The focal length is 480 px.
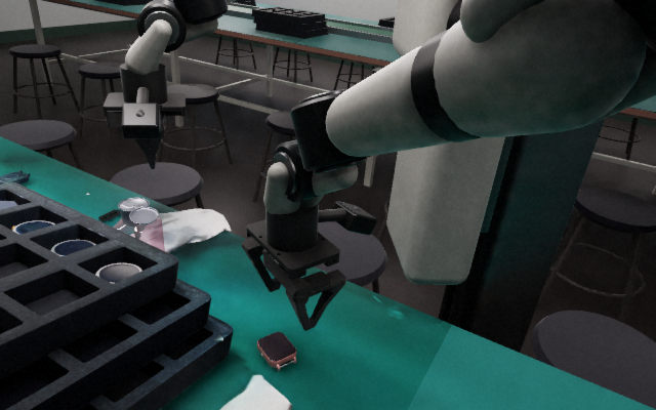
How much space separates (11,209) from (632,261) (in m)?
1.89

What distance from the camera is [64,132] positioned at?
6.518 ft

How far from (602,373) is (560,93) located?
1.05m

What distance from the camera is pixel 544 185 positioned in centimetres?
63.7

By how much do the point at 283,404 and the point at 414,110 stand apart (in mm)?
406

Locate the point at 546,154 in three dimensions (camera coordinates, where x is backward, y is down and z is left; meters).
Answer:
(-0.615, -0.065, -0.282)

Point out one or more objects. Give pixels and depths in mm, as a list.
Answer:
- pink watch case (272, 354): 598 mm
- white cloth (180, 224): 866 mm

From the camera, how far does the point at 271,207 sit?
0.48 metres

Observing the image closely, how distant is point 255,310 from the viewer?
2.257ft

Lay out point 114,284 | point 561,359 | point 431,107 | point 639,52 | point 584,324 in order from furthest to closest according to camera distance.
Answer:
point 584,324 → point 561,359 → point 114,284 → point 431,107 → point 639,52

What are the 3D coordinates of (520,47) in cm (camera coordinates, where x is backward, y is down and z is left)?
(-19.8, -6.5, -8.0)

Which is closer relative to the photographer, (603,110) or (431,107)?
(603,110)

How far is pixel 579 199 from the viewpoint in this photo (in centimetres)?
180.4

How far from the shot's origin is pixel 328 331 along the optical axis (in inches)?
26.02

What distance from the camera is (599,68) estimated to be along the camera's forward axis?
7.48 inches

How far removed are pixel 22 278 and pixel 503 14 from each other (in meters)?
0.52

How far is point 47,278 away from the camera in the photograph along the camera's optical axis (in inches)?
20.19

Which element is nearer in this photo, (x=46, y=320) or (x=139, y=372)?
(x=46, y=320)
